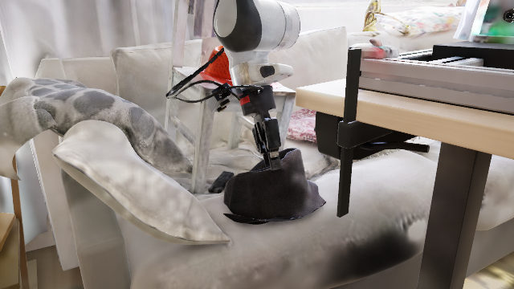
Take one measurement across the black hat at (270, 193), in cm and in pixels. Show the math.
True size ≈ 20.8 cm
Endpoints: (225, 216), (306, 176)
Size in pixels = √((306 - 225)² + (216 - 176)²) = 90 px
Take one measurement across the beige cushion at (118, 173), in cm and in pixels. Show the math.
True size ≈ 31.9 cm
Endpoints: (69, 129), (197, 244)
Size in pixels = √((197 - 69)² + (244 - 129)²) = 172 px
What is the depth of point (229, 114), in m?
1.32
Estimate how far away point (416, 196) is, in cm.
92.2
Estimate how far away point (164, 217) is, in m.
0.65
